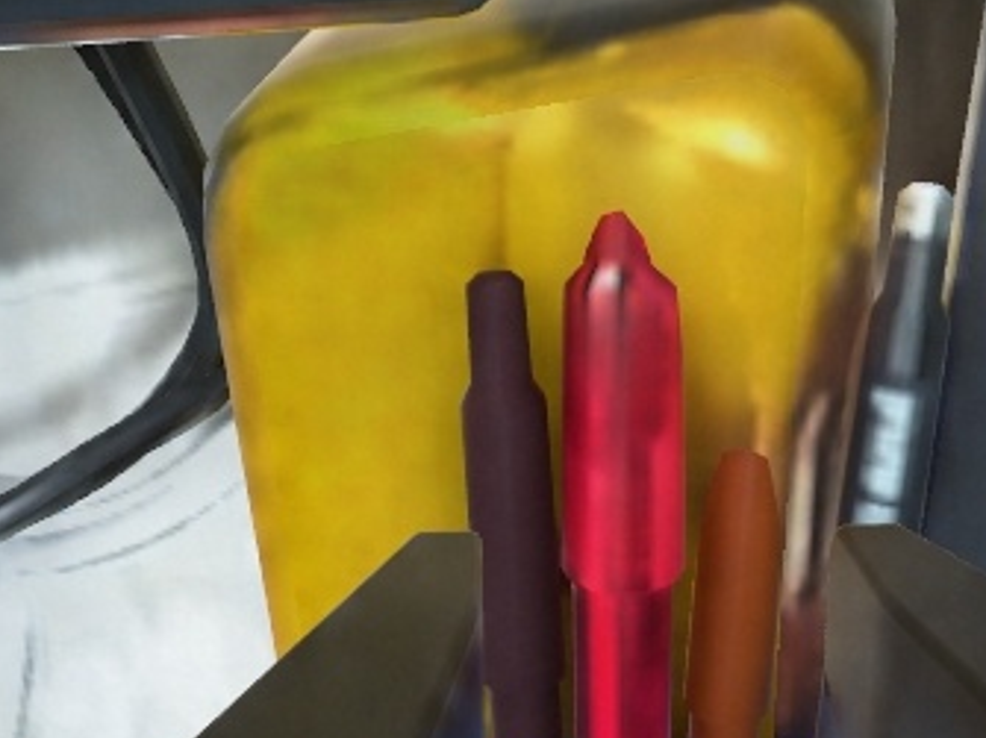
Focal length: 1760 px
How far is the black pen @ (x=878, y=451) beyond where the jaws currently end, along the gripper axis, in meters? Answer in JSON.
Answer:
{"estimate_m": 0.045}
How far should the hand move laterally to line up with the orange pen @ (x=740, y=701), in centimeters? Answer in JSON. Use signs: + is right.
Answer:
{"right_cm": 1.3}
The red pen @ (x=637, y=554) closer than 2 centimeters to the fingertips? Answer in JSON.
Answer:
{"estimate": false}
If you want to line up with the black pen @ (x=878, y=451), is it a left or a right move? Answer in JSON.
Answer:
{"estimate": "right"}
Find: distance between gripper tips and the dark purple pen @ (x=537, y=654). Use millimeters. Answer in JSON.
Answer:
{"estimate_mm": 52}
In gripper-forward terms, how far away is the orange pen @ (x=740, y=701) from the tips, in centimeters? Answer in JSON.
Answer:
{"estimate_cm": 4.5}
